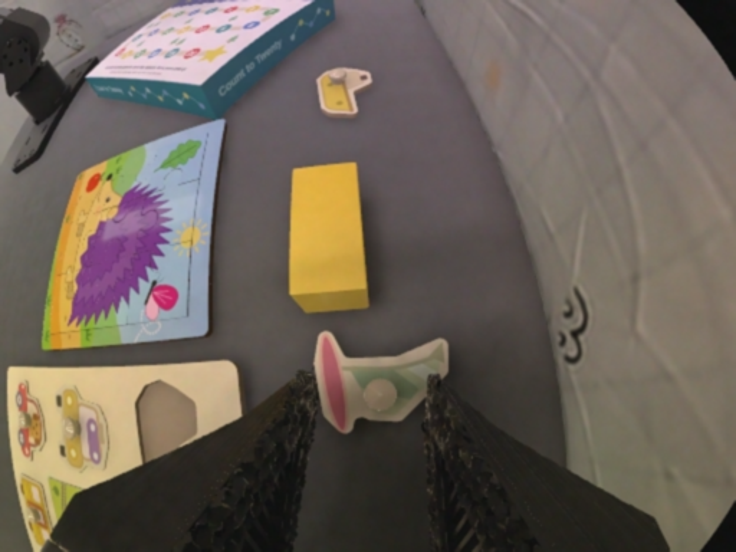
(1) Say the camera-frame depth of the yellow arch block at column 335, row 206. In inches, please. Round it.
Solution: Approximately 5 in.
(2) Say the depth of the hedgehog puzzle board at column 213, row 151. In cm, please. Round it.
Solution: Approximately 17 cm.
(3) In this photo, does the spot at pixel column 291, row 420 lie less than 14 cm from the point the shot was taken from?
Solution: Yep.
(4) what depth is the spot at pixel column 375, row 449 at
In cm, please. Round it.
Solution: Approximately 12 cm.
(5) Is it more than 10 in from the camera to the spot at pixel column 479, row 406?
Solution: Nope.
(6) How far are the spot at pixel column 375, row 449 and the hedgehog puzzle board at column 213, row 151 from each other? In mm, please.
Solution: Approximately 184 mm.
